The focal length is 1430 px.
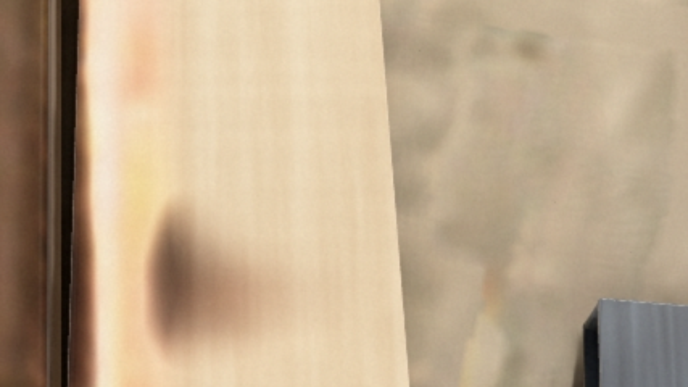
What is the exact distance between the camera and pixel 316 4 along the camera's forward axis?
0.225 m

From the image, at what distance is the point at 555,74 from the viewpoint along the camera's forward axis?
0.250 meters

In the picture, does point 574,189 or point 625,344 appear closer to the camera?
point 625,344

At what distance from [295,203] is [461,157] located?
0.043 m

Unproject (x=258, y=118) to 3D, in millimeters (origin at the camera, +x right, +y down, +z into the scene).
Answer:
(-13, -11, 215)

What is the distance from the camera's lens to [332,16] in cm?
22.4

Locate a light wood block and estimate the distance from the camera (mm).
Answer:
(236, 344), 198 mm

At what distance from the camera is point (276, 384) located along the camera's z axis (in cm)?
19.6

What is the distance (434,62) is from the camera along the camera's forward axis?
25.0cm

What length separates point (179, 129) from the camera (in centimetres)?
21.3

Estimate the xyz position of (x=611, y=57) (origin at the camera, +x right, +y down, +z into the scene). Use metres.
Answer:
(0.046, -0.023, 0.253)

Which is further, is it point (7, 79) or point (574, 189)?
point (574, 189)

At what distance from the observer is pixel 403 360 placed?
7.86 inches

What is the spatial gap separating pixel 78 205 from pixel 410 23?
7.5 cm

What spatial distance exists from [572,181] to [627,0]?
38 millimetres

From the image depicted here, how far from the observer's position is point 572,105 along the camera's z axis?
0.248m

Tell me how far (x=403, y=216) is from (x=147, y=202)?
1.89 inches
